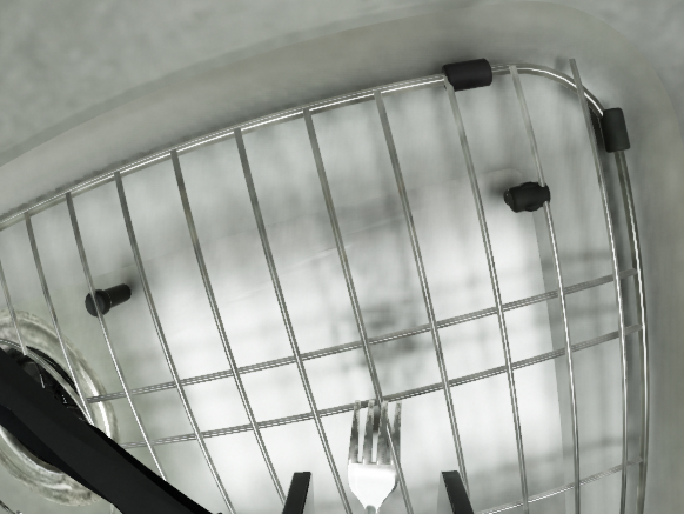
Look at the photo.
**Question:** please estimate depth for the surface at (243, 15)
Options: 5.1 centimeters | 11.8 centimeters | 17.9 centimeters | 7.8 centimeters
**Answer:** 11.8 centimeters

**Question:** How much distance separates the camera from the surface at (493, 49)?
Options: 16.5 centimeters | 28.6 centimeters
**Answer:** 16.5 centimeters

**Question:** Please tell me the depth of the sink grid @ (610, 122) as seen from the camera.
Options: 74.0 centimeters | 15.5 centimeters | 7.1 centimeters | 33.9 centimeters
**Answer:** 15.5 centimeters

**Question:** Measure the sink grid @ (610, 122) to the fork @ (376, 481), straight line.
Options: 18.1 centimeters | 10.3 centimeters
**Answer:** 18.1 centimeters

